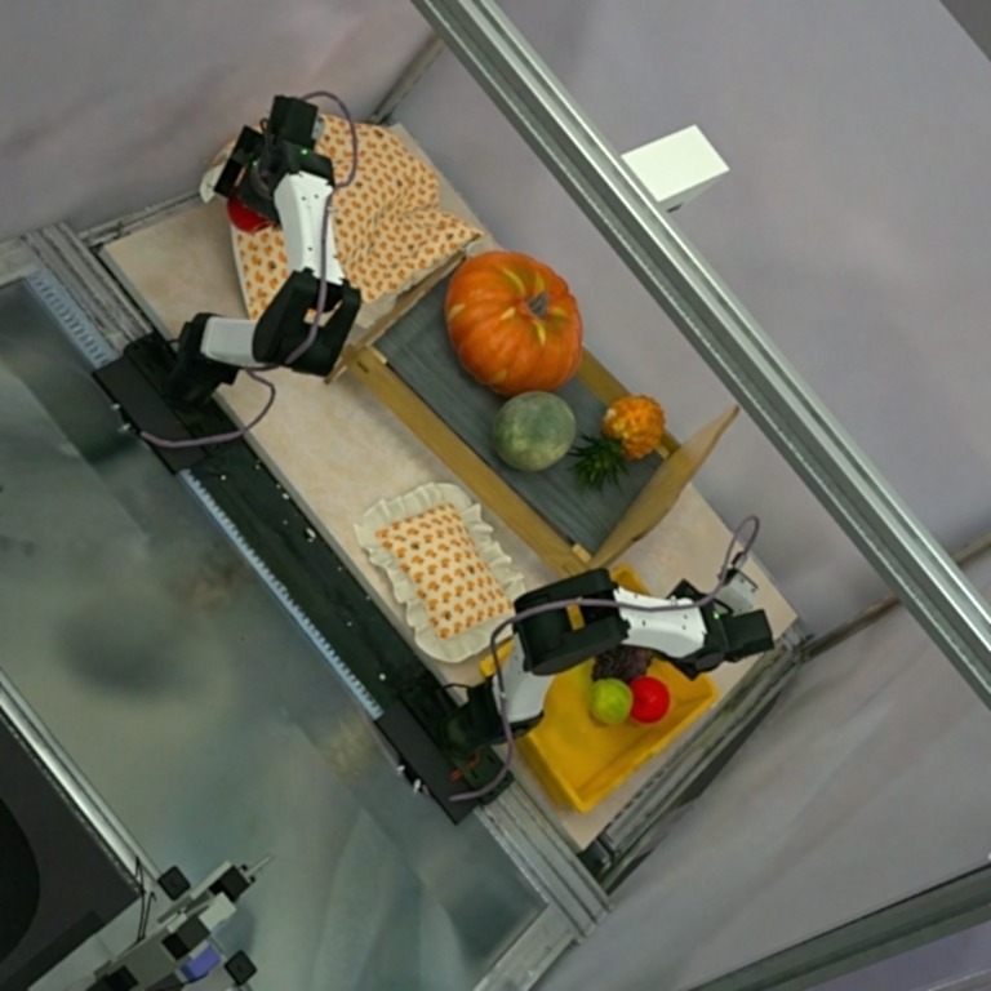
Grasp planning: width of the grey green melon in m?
0.12
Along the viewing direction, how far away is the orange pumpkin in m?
2.39
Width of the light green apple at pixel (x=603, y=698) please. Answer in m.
0.06
